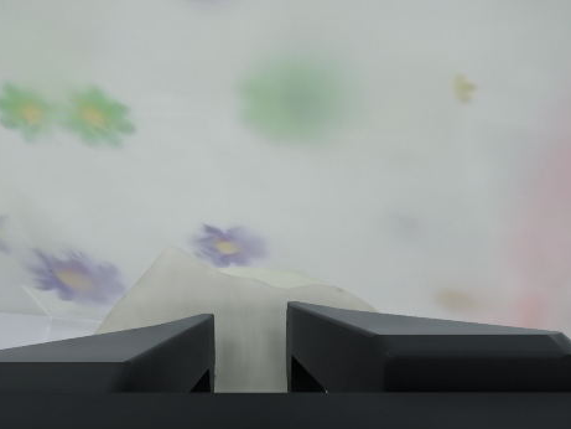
- camera range to pixel x=9, y=396: 46 mm
- camera-to-pixel x=307, y=337 distance: 90 mm
- nearest to cam (pixel x=300, y=356|pixel x=141, y=304): pixel x=300, y=356
- pixel x=40, y=331/pixel x=176, y=252 closer to camera: pixel x=176, y=252
